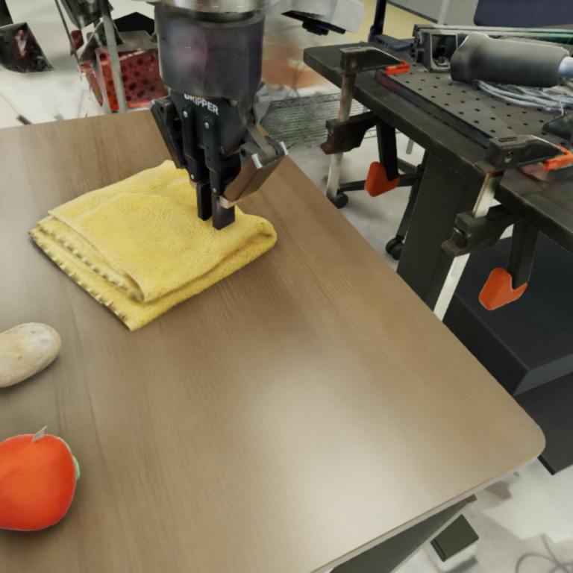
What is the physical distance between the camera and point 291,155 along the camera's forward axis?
2082 mm

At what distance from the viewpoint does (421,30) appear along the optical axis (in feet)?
2.104

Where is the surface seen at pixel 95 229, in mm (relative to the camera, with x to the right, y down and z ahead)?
(-179, -53, 441)

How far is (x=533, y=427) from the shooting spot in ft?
1.105

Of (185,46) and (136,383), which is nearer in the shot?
(185,46)

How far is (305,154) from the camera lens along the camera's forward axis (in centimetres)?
209.9

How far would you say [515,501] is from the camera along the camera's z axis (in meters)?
1.007

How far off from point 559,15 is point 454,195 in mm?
1126

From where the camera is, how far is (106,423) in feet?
1.054

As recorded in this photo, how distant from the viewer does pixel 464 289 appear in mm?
1093

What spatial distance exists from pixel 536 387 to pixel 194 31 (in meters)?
1.022

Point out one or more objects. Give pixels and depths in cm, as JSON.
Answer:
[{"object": "toy potato", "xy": [17, 351], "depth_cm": 32.1}, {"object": "yellow towel", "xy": [147, 237], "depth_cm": 44.0}]

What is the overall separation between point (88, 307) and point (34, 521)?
7.25 inches

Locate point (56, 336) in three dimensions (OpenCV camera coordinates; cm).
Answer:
(-16.8, 3.6, 34.4)

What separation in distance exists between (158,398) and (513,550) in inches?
36.27

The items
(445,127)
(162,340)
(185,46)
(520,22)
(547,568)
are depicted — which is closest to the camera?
(185,46)

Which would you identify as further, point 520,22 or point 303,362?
point 520,22

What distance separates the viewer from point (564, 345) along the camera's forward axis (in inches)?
38.82
